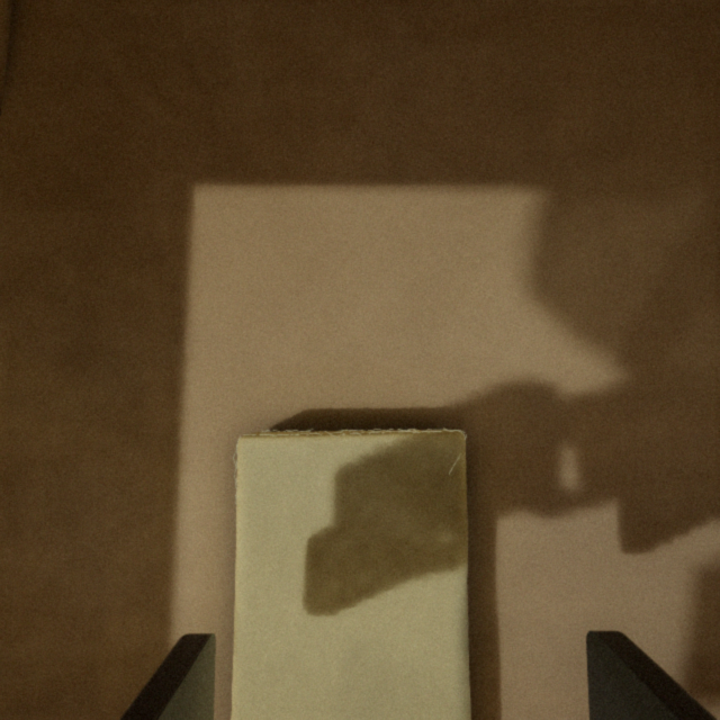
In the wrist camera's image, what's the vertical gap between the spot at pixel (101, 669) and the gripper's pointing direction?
0.03 meters down
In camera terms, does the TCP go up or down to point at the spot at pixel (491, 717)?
Down
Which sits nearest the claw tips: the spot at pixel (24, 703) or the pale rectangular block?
The pale rectangular block
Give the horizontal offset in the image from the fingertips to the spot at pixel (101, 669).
0.09 meters left
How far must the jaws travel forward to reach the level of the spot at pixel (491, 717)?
0.04 meters
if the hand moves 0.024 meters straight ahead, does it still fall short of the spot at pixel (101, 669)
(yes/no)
Yes
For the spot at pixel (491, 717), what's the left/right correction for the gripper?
0.03 meters right
